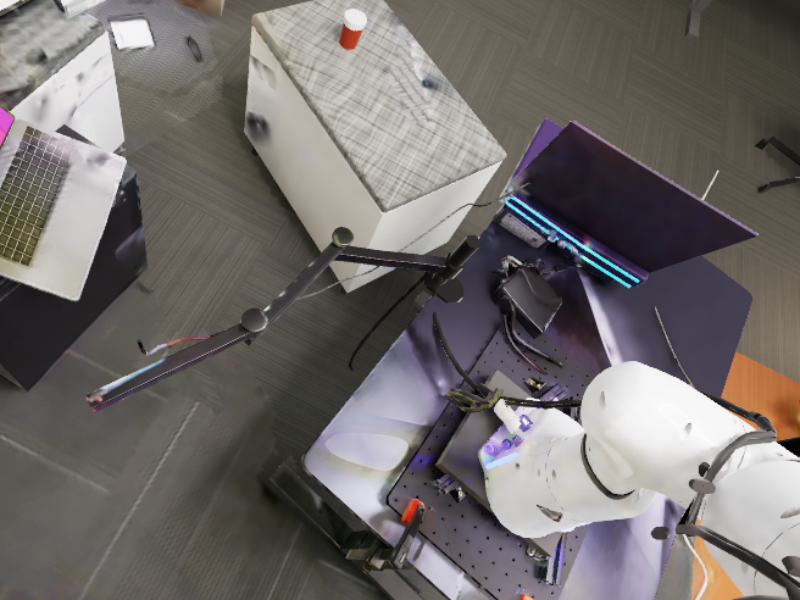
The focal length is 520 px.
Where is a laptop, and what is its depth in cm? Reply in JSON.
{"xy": [610, 185], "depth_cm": 91.1}
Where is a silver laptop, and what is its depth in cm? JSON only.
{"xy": [37, 234], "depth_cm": 109.7}
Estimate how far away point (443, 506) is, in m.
0.835
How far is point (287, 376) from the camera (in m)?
1.715
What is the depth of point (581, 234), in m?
1.079
